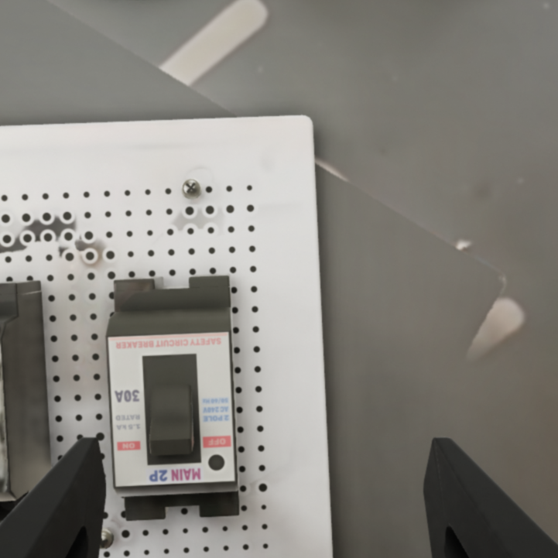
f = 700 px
point (234, 193) → point (337, 164) length (m): 0.036
point (285, 415) distance to camera (m): 0.210
distance from camera to point (234, 193) (m): 0.207
point (386, 152) depth from viewpoint (m): 0.223
point (37, 368) distance to camera (m): 0.196
distance from camera to point (93, 78) (m): 0.217
distance camera to point (337, 164) (m): 0.222
point (163, 81) depth estimate (m): 0.218
